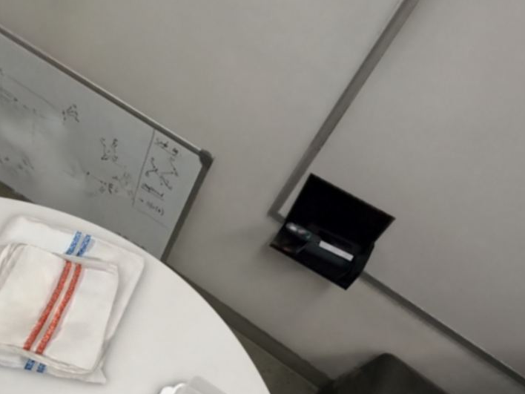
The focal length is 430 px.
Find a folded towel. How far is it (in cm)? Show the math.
Location: (68, 312)
Edges: (23, 356), (50, 251)
Apparent span = sqrt((50 - 23)**2 + (356 - 251)**2) = 108 px
Real span ~ 13.9 cm
Depth = focal length * real span / apparent span = 430 * 13.9 / 108 = 55.3 cm
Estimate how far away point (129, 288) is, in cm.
62.2
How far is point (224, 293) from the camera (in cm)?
140.9
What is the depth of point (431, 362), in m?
1.14
